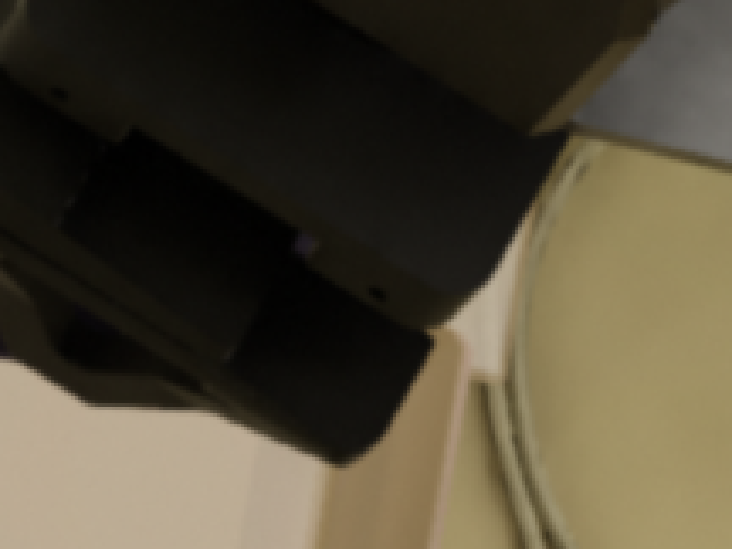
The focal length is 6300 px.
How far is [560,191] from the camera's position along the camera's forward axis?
0.94m

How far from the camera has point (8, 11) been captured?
768 millimetres

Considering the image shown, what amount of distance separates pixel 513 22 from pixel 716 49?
57mm

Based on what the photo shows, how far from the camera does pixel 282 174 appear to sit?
74.6cm

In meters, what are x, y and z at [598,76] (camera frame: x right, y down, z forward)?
(0.027, -0.023, 0.720)

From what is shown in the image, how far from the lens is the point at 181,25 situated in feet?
2.46

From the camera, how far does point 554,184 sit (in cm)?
94.2

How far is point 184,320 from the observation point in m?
0.76

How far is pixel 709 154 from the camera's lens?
0.76 metres

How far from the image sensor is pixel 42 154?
29.77 inches

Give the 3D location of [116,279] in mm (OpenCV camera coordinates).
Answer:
(-30, 1, 759)

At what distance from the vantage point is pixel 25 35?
74.5 cm

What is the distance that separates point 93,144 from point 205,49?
0.02 meters

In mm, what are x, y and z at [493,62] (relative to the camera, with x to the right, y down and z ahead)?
(15, -24, 725)
